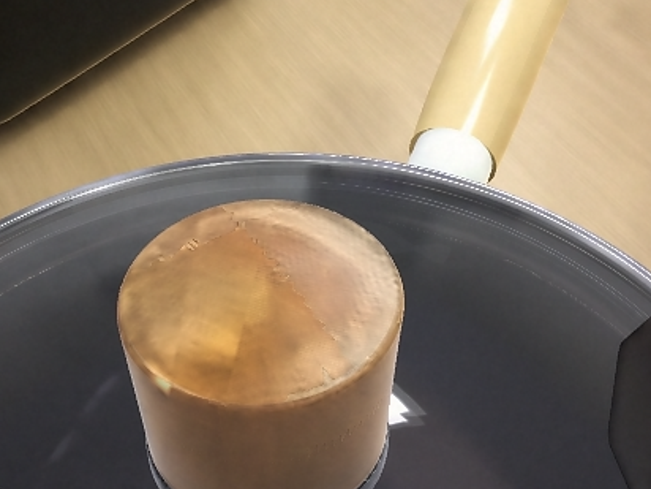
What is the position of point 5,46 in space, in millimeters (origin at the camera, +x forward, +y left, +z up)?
(341, 103, 63)

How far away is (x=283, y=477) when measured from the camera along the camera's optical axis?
0.132 metres

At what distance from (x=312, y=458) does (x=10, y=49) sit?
0.252 metres

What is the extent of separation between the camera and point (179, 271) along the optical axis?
13.4 cm

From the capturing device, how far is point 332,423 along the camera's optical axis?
0.127m

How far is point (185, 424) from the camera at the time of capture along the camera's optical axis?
4.97 inches

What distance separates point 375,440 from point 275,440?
0.065 feet

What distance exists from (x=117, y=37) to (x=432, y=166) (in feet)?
0.616

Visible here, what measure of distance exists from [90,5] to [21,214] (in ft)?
0.570

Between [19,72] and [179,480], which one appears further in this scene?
[19,72]

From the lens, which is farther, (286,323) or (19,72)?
(19,72)

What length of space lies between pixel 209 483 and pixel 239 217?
3.5 cm

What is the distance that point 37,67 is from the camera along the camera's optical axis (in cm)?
35.7

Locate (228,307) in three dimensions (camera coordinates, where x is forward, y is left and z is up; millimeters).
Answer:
(128, 12, -8)

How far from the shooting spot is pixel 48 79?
36.6 cm

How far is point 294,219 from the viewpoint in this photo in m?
0.141

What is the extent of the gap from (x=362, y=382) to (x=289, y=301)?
0.013 metres

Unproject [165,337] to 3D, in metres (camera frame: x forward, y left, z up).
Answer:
(0.126, 0.019, -0.011)

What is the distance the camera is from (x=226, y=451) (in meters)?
0.127

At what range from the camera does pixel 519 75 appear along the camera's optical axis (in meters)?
0.259
